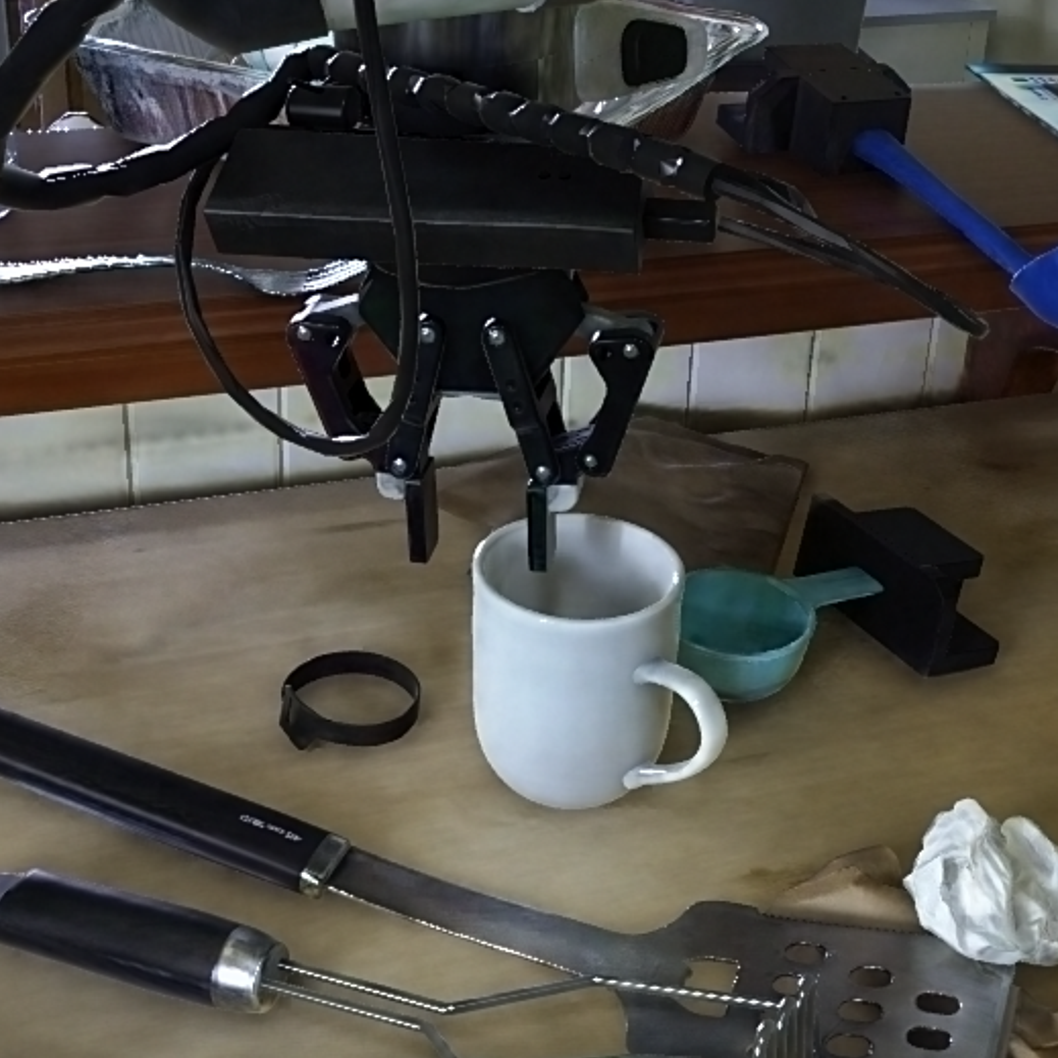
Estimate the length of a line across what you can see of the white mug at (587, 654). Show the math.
Real span ≈ 8.5 cm
Edge pixels: (473, 686), (680, 629)
Span in pixels = √((680 - 473)² + (686 - 629)²) = 215 px
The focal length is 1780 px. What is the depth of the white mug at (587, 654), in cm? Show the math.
Depth = focal length × real span / span in pixels = 1780 × 8.5 / 215 = 70.4 cm
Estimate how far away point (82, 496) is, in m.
0.961
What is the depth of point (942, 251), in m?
0.875
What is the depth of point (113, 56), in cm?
89.2
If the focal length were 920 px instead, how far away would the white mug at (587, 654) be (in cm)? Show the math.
Depth = focal length × real span / span in pixels = 920 × 8.5 / 215 = 36.4 cm
